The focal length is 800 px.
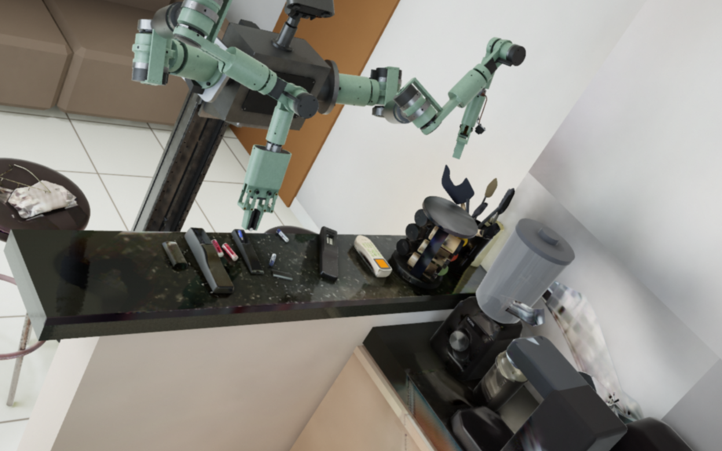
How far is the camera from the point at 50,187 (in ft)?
8.029

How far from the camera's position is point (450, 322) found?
7.430 feet

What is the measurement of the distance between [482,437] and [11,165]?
1.635m

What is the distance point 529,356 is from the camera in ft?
6.256

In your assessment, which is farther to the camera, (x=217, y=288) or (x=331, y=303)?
(x=331, y=303)

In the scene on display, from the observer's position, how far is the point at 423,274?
2.219 m

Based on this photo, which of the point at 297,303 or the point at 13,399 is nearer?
the point at 297,303

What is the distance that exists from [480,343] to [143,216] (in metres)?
1.252

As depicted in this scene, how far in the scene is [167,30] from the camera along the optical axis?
1793 millimetres

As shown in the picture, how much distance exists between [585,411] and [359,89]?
46.41 inches

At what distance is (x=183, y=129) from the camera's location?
8.354ft

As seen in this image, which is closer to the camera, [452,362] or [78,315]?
[78,315]

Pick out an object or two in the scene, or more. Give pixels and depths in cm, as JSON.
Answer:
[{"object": "plastic wrapper", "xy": [36, 204], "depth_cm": 235.5}, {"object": "grey cylindrical container", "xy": [531, 274], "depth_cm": 209.0}, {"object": "white remote", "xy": [380, 269], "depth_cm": 214.6}, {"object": "large dark grey handset", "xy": [204, 259], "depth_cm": 182.7}, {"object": "black appliance", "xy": [585, 431], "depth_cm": 177.9}]

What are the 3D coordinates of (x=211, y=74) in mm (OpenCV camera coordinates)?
(-401, -404, 2138)

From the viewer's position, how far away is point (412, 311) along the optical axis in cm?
222.5

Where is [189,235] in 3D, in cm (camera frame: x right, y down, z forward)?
(-40.5, 2.5, 188.3)

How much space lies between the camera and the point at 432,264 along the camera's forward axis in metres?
2.215

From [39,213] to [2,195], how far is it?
121mm
